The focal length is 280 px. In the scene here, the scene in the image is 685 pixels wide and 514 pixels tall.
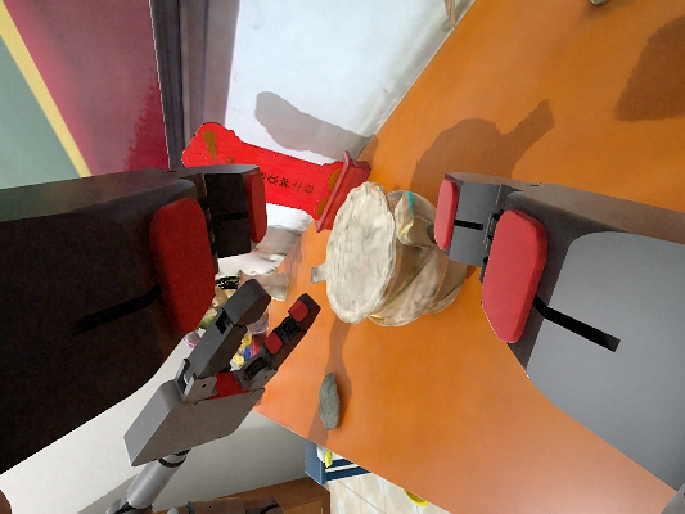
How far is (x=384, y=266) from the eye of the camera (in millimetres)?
258

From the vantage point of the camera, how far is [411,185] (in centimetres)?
41.7

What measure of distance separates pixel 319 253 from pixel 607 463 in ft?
2.104

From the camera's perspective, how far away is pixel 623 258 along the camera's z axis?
46 millimetres

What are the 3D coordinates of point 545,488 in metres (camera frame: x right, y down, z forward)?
(0.159, 0.181, 0.207)

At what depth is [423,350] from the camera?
348 millimetres

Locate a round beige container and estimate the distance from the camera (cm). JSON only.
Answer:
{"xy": [393, 235], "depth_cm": 24.7}

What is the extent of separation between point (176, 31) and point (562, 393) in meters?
0.478

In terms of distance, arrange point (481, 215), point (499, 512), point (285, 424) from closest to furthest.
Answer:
point (481, 215) < point (499, 512) < point (285, 424)

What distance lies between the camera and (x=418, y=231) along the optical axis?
0.842 ft

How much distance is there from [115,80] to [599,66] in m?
0.562

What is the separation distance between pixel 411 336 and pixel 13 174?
0.812 m

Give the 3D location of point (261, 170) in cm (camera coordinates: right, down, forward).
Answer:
(-14.7, -15.9, 51.7)

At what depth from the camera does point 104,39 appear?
0.353 m

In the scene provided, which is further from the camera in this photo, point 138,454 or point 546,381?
point 138,454

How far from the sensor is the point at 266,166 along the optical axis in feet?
1.684

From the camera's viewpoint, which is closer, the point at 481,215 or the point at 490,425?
the point at 481,215

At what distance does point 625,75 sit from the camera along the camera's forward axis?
0.641 ft
